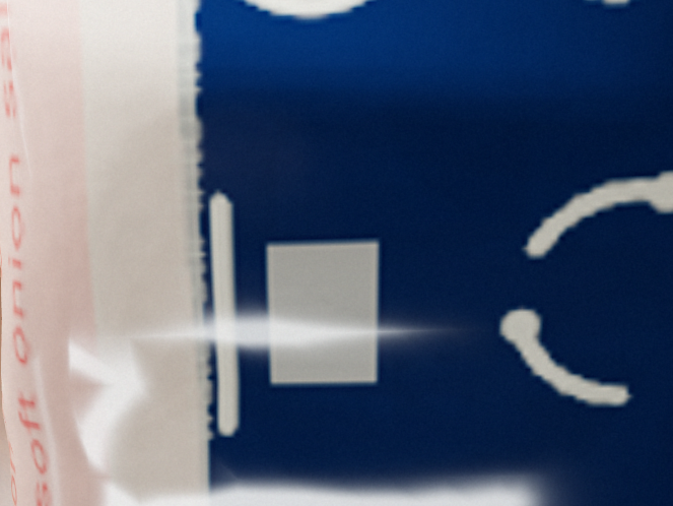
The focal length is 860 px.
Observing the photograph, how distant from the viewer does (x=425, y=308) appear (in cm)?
3.9

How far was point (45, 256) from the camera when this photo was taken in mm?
40

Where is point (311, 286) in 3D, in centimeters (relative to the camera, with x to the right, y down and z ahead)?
(-0.1, 0.1, 4.0)

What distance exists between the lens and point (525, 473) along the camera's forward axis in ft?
0.135

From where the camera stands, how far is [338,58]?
37 millimetres

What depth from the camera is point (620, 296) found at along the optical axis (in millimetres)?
38

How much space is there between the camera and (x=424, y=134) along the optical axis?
1.46 inches

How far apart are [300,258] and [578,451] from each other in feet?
0.052

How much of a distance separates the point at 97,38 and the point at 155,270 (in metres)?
0.011

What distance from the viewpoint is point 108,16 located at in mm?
37

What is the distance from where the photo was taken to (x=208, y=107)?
3.8cm

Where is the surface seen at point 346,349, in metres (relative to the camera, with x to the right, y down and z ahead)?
(0.000, 0.004, 0.041)

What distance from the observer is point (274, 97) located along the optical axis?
37 mm

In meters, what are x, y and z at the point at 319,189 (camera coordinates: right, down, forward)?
(-0.001, -0.003, 0.038)
